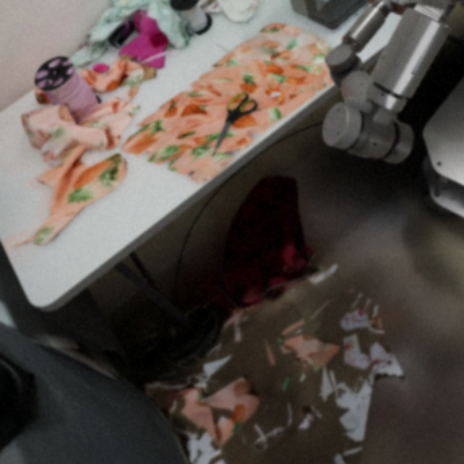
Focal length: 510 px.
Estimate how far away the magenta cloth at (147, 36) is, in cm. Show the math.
Actual size: about 13.0 cm
Edge pixels: (138, 61), (154, 20)
Size in the image = sqrt((154 - 138)^2 + (61 - 20)^2) = 44 px
Depth = focal length * actual size / size in the image = 510 * 13.0 / 44 = 150.7 cm
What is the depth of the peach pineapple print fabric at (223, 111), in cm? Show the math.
Actual size: about 54.9 cm
Edge pixels: (158, 164), (318, 37)
Size in the image = sqrt((318 - 158)^2 + (164 - 37)^2) = 204 px
Depth = focal length * actual size / size in the image = 510 * 54.9 / 204 = 137.2 cm
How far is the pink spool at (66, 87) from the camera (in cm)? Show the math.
Actual size: about 10.8 cm
Edge pixels: (51, 102), (80, 75)
Size in the image = sqrt((80 - 51)^2 + (102 - 75)^2) = 40 px
Depth = focal length * actual size / size in the image = 510 * 10.8 / 40 = 137.7 cm
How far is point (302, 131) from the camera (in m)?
2.24
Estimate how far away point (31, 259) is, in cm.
124.4
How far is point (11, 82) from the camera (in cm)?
154.7
